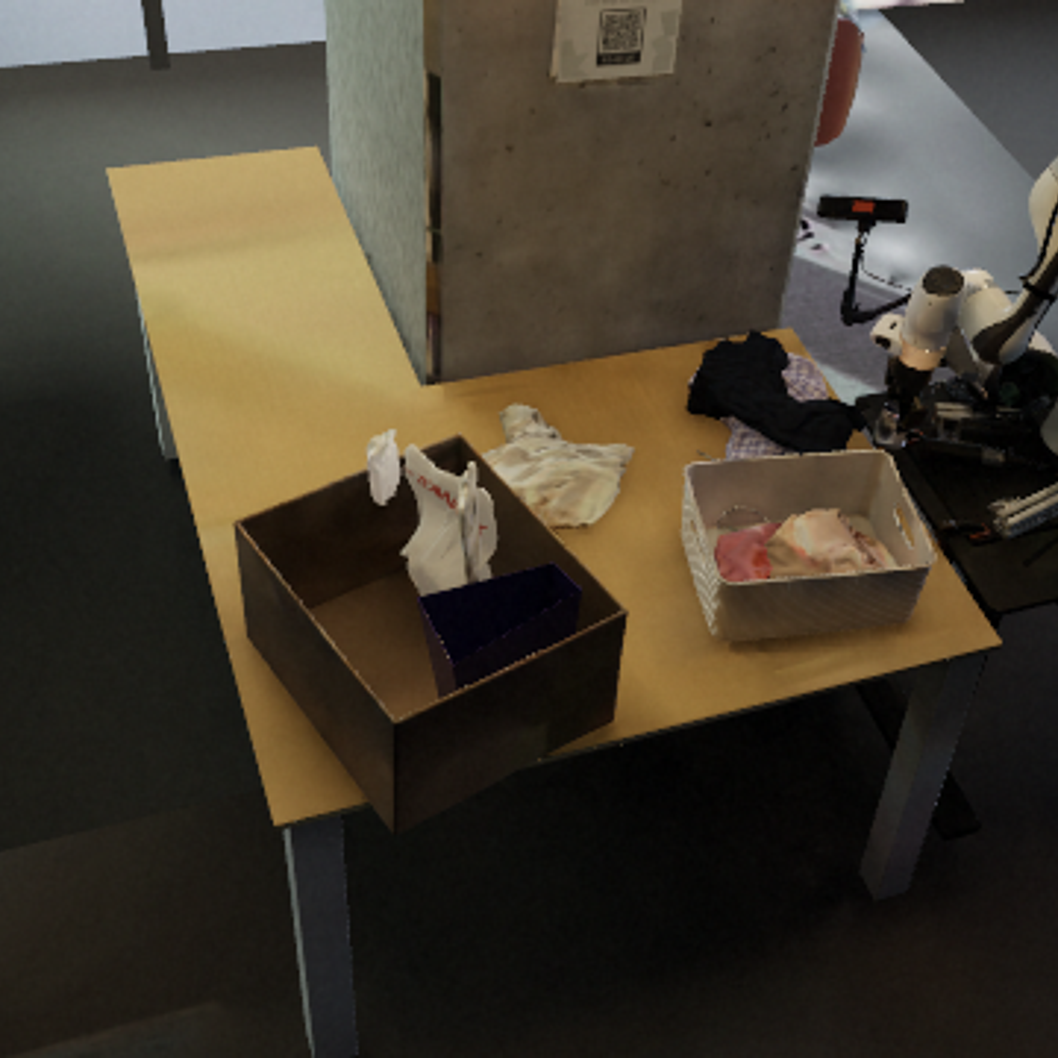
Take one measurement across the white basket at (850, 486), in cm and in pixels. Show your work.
Real size ≈ 41.5 cm
Edges: (685, 554), (925, 531)
Size in the image = sqrt((925 - 685)^2 + (554 - 531)^2) = 241 px
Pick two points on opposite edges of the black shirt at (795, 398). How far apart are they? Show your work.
Real size ≈ 33.8 cm
Edges: (702, 364), (866, 425)
Size in the image = sqrt((866 - 702)^2 + (425 - 364)^2) = 175 px
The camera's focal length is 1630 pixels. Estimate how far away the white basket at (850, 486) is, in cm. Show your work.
Depth = focal length * real size / size in the image = 1630 * 41.5 / 241 = 280.7 cm
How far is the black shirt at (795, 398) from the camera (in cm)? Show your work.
Depth = focal length * real size / size in the image = 1630 * 33.8 / 175 = 314.8 cm
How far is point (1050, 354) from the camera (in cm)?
320.1
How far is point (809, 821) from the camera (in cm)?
349.4
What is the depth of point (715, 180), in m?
3.07
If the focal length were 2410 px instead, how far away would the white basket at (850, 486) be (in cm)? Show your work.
Depth = focal length * real size / size in the image = 2410 * 41.5 / 241 = 415.0 cm
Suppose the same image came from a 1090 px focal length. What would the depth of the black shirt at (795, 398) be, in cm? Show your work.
Depth = focal length * real size / size in the image = 1090 * 33.8 / 175 = 210.5 cm
